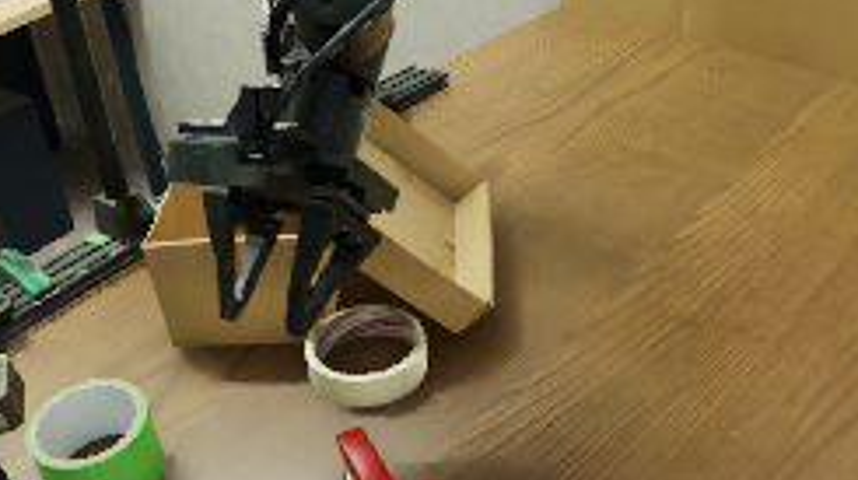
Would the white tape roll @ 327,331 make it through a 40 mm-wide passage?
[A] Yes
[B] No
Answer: [B]
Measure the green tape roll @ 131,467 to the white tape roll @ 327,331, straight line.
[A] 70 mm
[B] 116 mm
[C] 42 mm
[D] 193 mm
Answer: [D]
